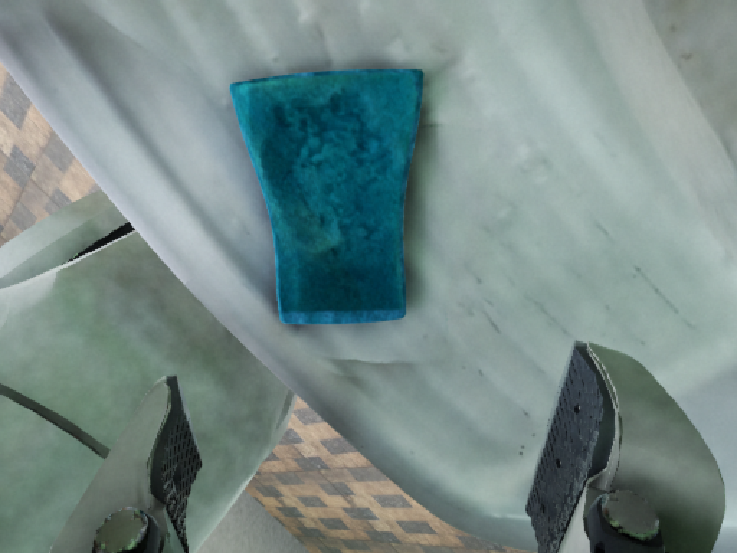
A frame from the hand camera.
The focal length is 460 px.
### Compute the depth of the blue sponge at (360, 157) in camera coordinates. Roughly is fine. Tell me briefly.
Close to 0.20 m.

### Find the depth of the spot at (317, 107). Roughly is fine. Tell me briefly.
Estimated at 0.19 m.

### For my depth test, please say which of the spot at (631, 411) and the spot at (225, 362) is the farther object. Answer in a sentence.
The spot at (225, 362) is deeper.

